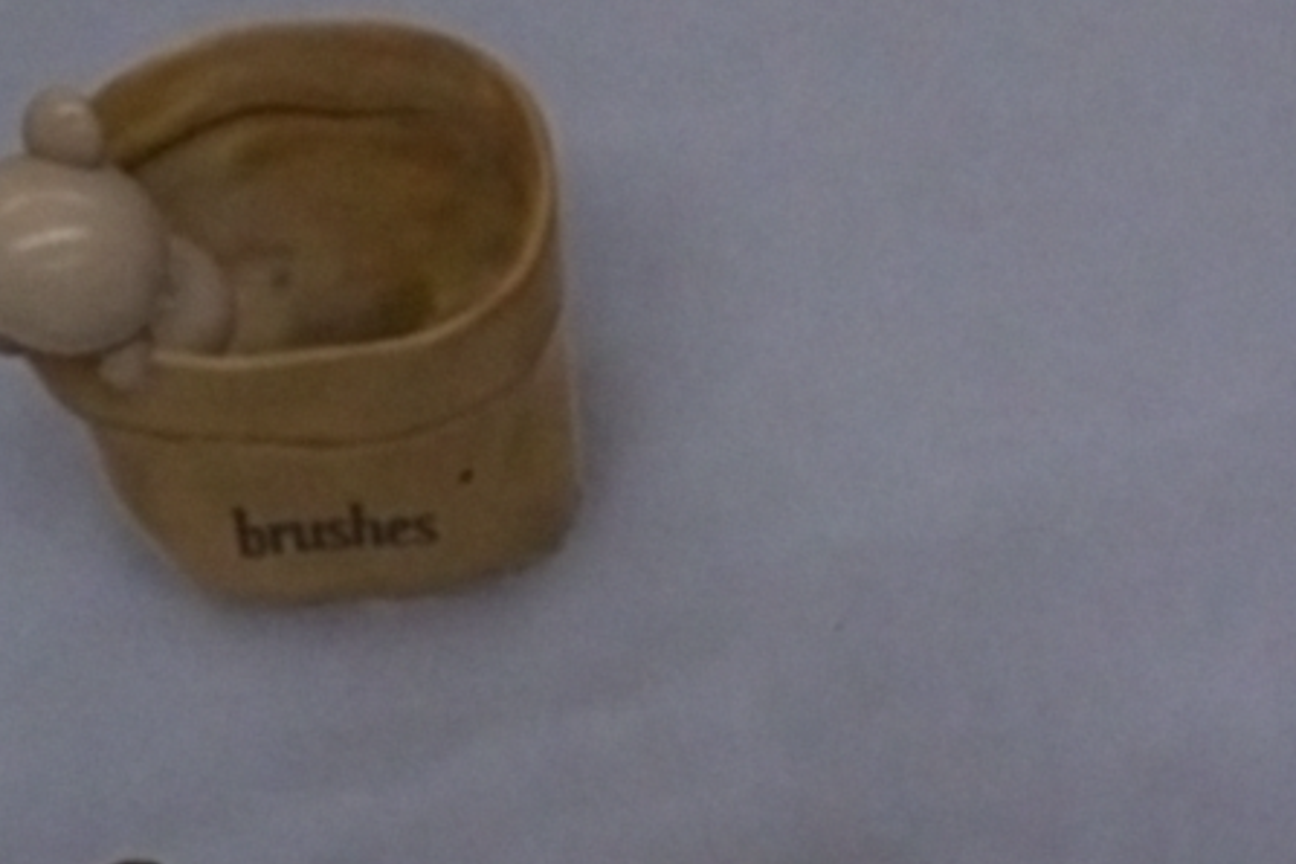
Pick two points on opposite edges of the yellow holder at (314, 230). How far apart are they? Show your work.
Physical size ≈ 9.4 cm
Opposite edges: (211, 32), (257, 602)
Size in pixels = √((257 − 211)² + (602 − 32)²) = 572 px
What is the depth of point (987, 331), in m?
0.29
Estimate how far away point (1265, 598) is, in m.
0.26
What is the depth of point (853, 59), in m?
0.33
